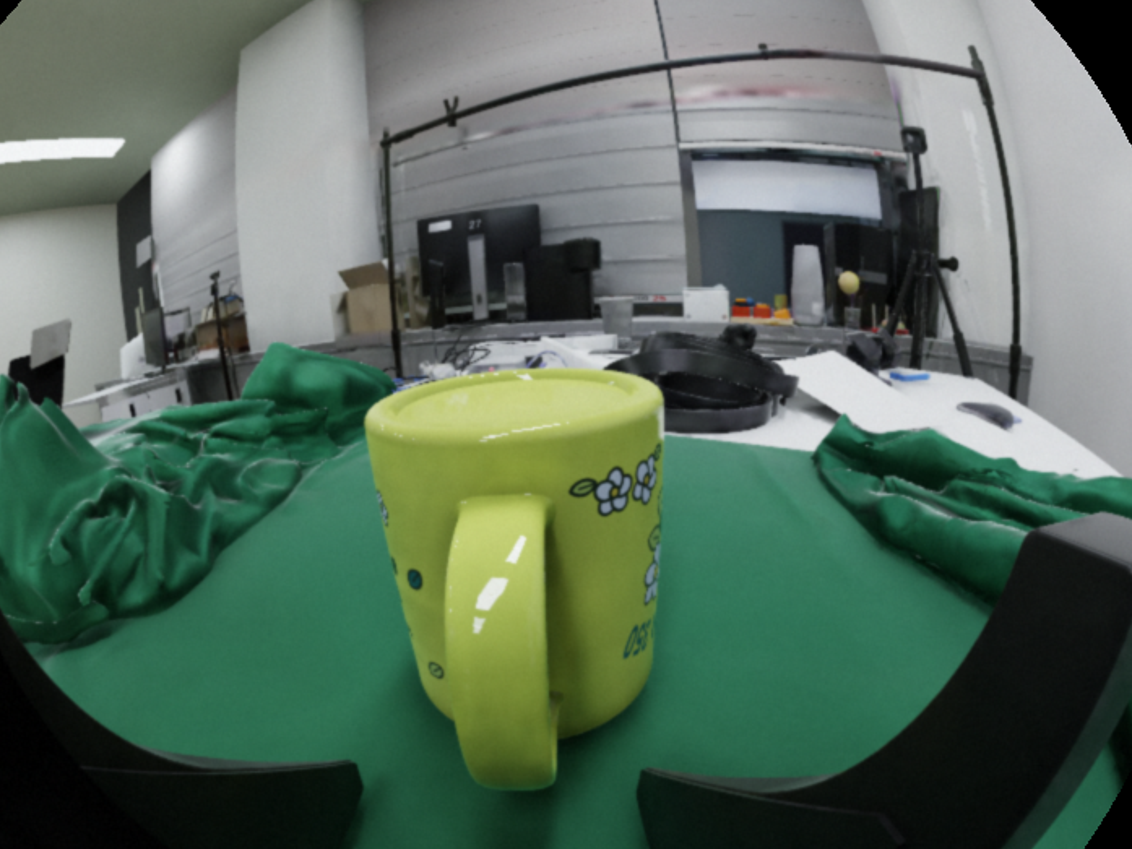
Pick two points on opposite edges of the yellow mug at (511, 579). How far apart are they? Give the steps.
True size ~ 7.2 cm
Edges: (401, 599), (659, 554)
Size in the image = sqrt((659 - 401)**2 + (599 - 554)**2) = 262 px
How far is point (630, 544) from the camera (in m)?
0.111
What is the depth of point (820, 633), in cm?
14.8
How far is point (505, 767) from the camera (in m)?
0.075
